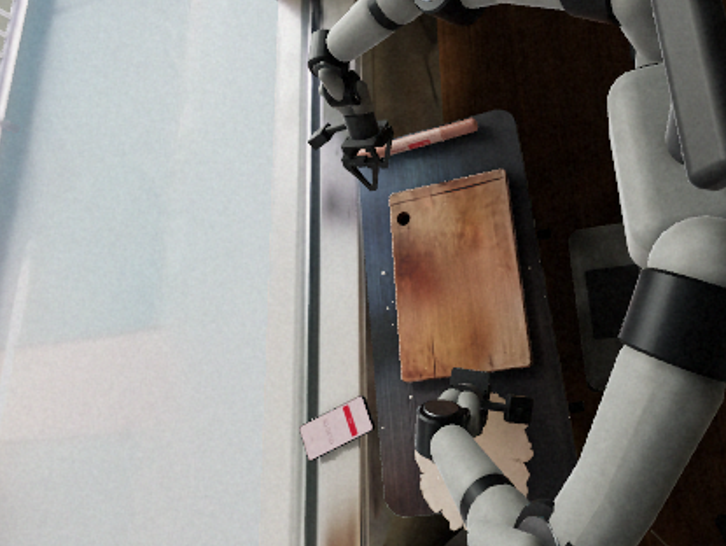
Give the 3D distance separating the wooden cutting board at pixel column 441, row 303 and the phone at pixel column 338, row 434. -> Straight line: 0.340 metres.
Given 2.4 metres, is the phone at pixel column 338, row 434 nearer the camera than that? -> Yes.
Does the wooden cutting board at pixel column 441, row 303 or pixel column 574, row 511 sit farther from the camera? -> The more distant is the wooden cutting board at pixel column 441, row 303.
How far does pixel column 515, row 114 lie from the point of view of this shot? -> 1.746 metres, roughly.
